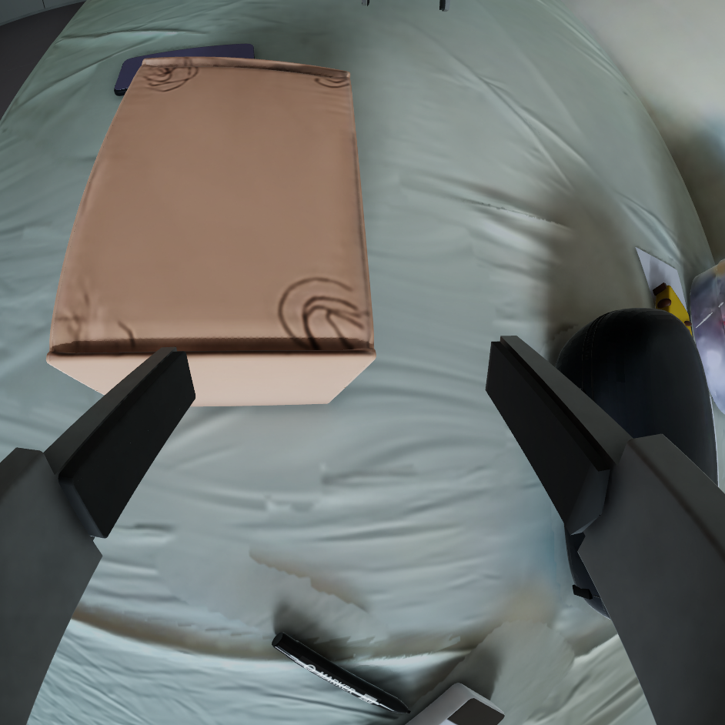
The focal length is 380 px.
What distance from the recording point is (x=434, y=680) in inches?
9.06

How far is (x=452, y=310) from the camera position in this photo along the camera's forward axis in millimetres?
301

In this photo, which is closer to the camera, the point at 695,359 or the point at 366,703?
the point at 366,703

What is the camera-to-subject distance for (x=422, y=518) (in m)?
0.258

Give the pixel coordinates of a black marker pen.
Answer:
[302, 659]

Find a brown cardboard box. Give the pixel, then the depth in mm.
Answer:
(250,258), 151 mm

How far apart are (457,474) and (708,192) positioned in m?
0.898

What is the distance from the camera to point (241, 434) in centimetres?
23.6

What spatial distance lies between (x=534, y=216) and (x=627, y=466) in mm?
392

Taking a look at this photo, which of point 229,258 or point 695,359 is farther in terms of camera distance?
point 695,359

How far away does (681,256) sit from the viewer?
0.475 metres

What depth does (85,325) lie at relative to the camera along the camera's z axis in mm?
125

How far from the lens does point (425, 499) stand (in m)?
0.262

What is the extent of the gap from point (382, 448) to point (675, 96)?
1.092 metres

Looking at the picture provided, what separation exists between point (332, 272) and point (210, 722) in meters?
0.328

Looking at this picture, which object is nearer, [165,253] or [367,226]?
[165,253]

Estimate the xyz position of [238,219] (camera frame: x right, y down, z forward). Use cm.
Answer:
(-5.5, -6.3, 15.4)

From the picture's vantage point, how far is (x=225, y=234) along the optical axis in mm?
151

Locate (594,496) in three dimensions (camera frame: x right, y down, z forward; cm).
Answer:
(3.0, 1.7, 4.0)
